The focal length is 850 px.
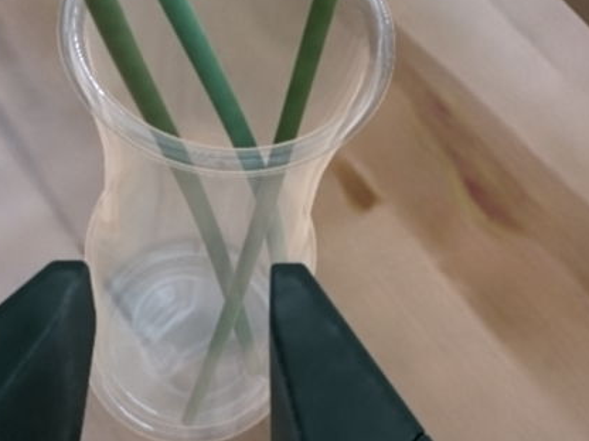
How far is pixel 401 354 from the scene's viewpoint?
246 millimetres

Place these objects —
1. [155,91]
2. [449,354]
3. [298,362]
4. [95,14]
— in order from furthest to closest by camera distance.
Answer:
1. [449,354]
2. [155,91]
3. [95,14]
4. [298,362]

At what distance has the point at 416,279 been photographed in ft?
0.844

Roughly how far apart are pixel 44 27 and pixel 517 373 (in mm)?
186

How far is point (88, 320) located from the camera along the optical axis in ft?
0.327

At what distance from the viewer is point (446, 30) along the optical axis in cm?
30.2

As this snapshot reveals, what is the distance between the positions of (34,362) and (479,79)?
24.0 cm

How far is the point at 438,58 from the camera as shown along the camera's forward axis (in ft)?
0.972

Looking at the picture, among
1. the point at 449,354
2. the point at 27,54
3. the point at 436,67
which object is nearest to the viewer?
the point at 449,354

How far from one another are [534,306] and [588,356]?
2.1 centimetres

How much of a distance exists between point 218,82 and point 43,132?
142 mm

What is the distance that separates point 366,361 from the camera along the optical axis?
0.080 meters

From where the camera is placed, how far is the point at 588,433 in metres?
0.244

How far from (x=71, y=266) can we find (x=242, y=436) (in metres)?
0.143

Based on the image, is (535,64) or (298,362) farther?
(535,64)

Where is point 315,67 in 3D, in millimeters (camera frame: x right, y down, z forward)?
(3, -24, 131)

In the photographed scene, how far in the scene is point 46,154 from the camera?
0.257 meters

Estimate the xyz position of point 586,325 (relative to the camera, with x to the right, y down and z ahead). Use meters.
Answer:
(0.089, 0.032, 0.259)

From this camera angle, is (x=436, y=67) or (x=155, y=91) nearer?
(x=155, y=91)

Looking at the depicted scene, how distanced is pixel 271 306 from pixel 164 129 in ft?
0.193

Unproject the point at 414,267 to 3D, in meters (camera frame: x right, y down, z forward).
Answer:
(0.036, 0.014, 0.259)

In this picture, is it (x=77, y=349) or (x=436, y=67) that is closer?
(x=77, y=349)

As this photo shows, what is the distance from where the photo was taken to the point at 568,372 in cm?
25.1
